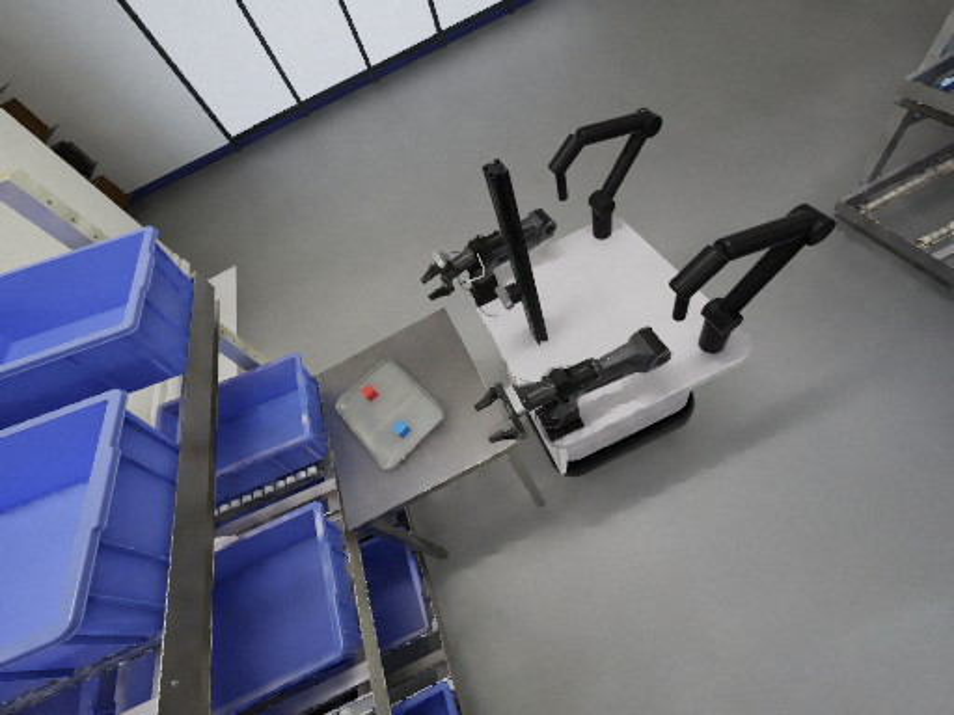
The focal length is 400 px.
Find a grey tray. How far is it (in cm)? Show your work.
Location: (382, 410)
Edges: (359, 441), (417, 383)
Apparent span = √((417 - 359)² + (441 - 383)²) = 82 px
Physical span ≈ 25.9 cm
Distance from the camera = focal length · physical span / apparent span = 400 · 25.9 / 82 = 126.3 cm
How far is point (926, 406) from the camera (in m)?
1.596
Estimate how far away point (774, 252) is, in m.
0.924
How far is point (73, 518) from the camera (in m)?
0.700
